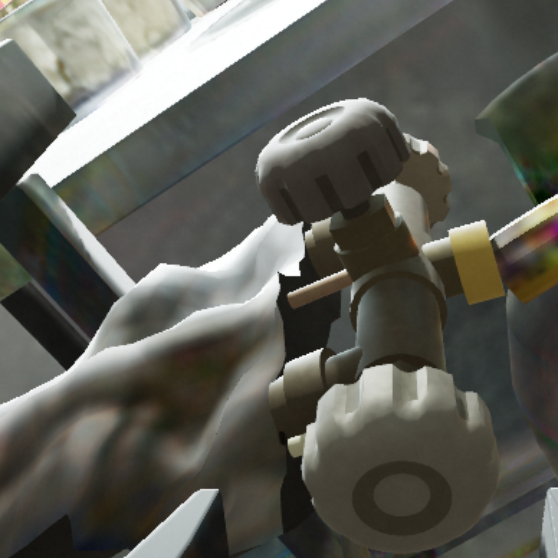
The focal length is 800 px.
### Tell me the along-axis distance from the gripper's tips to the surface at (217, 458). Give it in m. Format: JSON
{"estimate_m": 0.027}

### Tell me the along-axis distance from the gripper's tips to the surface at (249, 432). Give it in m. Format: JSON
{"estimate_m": 0.029}

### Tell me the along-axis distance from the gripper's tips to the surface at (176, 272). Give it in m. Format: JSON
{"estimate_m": 0.100}

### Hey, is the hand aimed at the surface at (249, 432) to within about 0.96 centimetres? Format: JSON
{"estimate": false}

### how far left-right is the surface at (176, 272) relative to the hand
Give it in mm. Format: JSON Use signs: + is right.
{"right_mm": -52}

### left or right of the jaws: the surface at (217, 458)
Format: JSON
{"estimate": "left"}

